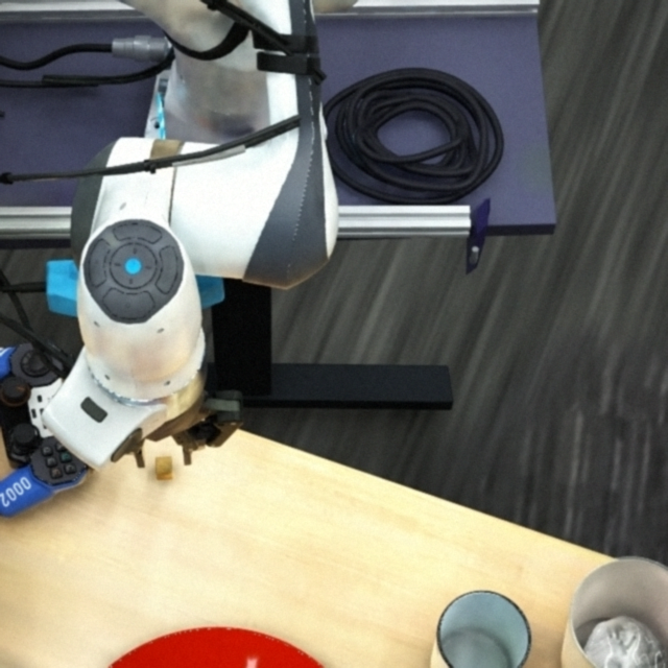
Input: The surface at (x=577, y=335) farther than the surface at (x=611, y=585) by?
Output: roughly 1.29 m
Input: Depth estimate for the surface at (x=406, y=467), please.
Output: roughly 2.81 m
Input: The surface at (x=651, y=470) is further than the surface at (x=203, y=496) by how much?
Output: roughly 1.11 m
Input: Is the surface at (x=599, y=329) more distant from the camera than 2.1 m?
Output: yes
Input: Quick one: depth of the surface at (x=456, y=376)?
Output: roughly 2.87 m
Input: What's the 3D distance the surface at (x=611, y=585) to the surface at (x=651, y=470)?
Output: roughly 1.22 m
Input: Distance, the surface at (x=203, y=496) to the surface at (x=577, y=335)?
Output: roughly 1.29 m
